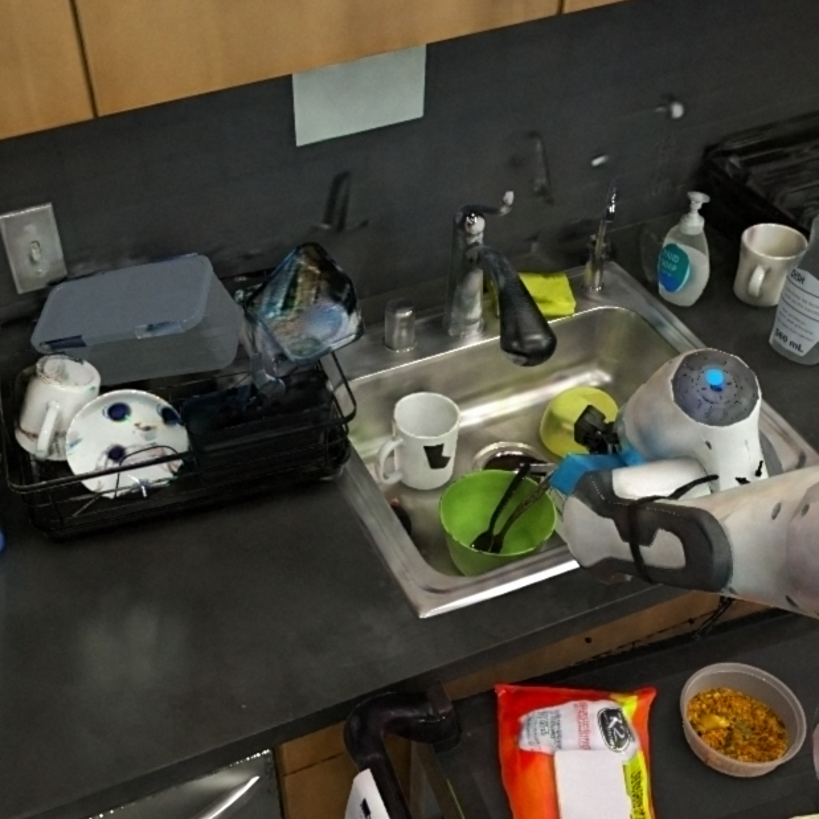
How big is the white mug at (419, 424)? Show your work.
Physical span ≈ 13.0 cm
Opposite edges: (410, 486), (425, 391)
Apparent span = sqrt((425 - 410)^2 + (486 - 391)^2) = 96 px
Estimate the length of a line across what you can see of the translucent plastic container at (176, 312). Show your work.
Physical span ≈ 24.8 cm
Opposite edges: (31, 340), (240, 305)
Apparent span = sqrt((240 - 31)^2 + (340 - 305)^2) = 212 px
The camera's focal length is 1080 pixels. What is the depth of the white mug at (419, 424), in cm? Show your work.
Depth = focal length * physical span / apparent span = 1080 * 13.0 / 96 = 146.2 cm
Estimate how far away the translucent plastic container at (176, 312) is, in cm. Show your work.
Depth = focal length * physical span / apparent span = 1080 * 24.8 / 212 = 126.3 cm
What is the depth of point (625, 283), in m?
1.56
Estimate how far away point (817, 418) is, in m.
1.35
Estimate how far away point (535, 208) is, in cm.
157.7
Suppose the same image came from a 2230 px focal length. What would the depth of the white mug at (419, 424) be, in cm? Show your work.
Depth = focal length * physical span / apparent span = 2230 * 13.0 / 96 = 302.0 cm
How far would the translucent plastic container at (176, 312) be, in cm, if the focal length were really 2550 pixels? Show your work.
Depth = focal length * physical span / apparent span = 2550 * 24.8 / 212 = 298.3 cm
